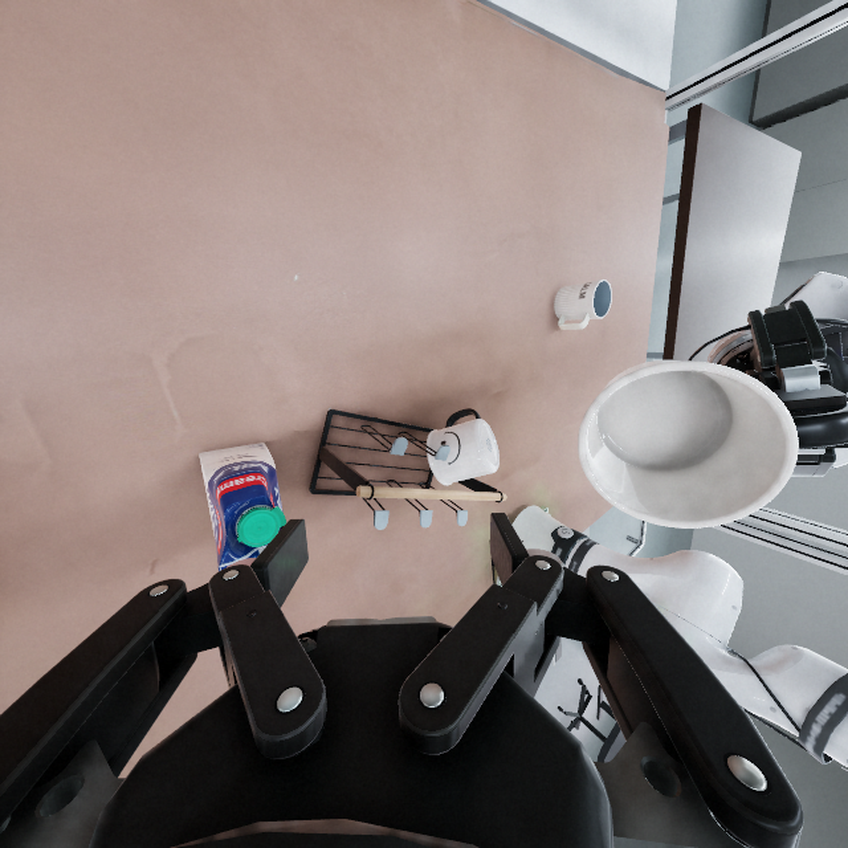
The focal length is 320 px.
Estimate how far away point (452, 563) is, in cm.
72.1
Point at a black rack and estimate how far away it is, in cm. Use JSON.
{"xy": [351, 477], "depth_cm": 38.5}
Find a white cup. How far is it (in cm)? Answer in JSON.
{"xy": [708, 444], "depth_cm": 23.2}
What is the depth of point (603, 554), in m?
0.646
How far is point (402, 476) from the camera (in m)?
0.590
